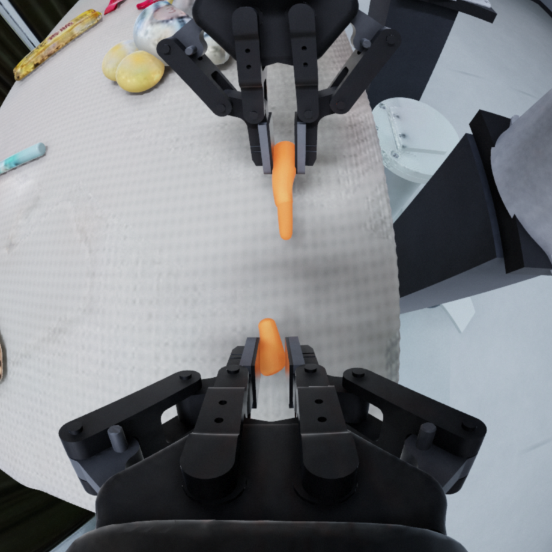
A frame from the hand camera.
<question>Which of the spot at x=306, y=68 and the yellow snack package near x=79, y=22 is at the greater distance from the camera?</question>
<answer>the yellow snack package near x=79, y=22</answer>
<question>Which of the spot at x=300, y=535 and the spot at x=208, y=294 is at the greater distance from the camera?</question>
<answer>the spot at x=208, y=294</answer>
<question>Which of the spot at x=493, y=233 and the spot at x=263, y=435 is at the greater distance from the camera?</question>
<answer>the spot at x=493, y=233</answer>
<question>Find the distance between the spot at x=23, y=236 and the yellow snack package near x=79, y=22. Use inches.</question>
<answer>~17.6 inches</answer>
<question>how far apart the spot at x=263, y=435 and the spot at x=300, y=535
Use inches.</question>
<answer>~2.2 inches</answer>
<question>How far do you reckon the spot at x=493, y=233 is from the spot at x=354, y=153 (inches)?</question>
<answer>~6.0 inches</answer>
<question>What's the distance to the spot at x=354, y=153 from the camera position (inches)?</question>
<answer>~9.5 inches</answer>
